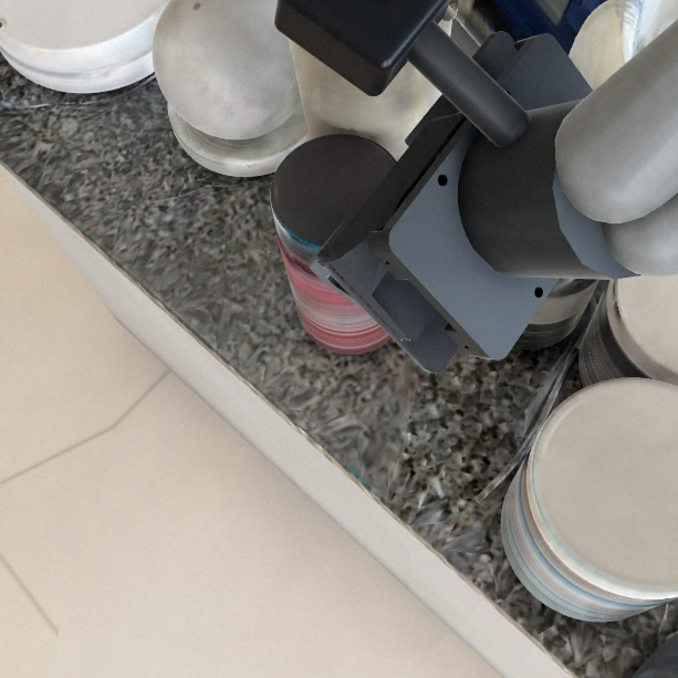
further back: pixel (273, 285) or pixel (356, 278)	pixel (273, 285)
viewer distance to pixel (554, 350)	21.2 inches
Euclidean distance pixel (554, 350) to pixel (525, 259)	10.1 inches
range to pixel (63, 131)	24.4 inches
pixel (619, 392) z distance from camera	15.7 inches
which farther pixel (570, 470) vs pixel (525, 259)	pixel (570, 470)
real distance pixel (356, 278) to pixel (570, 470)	5.6 inches
